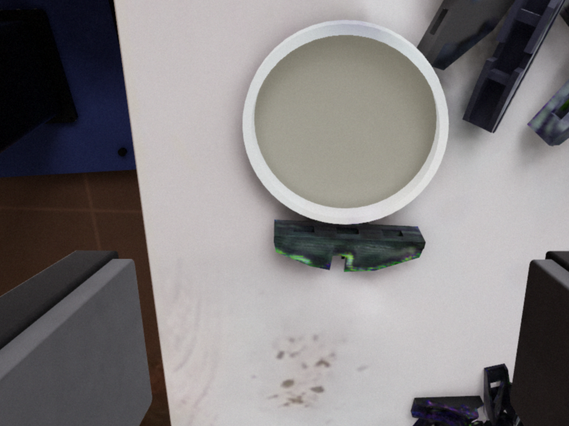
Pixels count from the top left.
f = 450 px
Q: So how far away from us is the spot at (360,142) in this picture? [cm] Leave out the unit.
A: 19.7
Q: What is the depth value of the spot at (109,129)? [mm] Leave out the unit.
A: 943
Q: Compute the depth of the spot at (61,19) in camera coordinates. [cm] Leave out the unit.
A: 84.8
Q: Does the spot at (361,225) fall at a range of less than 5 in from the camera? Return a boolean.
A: False
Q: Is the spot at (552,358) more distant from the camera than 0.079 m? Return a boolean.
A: False
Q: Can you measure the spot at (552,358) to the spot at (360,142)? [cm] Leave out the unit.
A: 14.7
